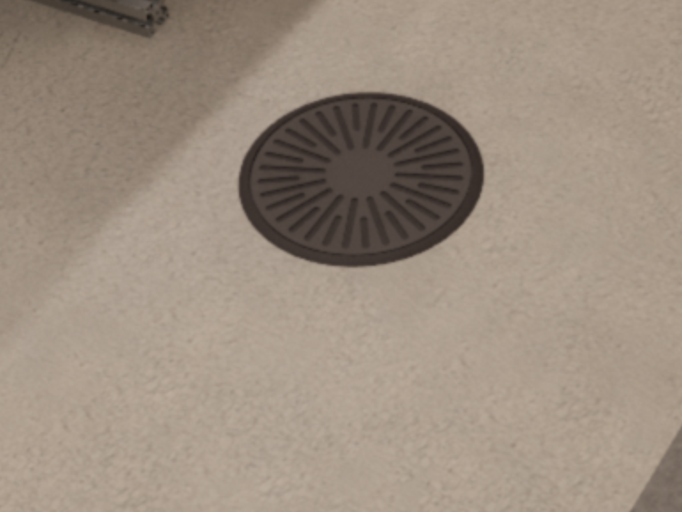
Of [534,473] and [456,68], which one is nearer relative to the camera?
[534,473]

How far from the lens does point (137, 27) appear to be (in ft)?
5.599

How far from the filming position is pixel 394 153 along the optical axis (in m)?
1.567

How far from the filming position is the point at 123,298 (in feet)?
4.819

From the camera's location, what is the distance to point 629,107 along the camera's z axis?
5.210ft

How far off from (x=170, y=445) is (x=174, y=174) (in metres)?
0.320

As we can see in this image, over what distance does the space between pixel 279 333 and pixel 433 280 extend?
0.479 feet

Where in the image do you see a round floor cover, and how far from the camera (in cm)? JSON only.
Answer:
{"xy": [349, 188], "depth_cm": 153.6}

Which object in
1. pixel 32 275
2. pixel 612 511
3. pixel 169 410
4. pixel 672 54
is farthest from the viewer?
pixel 672 54

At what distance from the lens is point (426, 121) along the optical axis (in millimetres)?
1594

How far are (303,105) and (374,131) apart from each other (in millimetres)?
83

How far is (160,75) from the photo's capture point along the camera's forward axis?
167.0 centimetres

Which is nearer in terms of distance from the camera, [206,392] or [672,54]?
[206,392]

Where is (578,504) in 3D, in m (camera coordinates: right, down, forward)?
(0.187, 0.195, 1.288)

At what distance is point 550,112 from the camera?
159.1 cm

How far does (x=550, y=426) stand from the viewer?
1340 millimetres

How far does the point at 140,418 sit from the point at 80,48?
49.5 cm

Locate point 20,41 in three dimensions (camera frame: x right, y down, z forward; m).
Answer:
(-0.335, -0.224, 1.723)
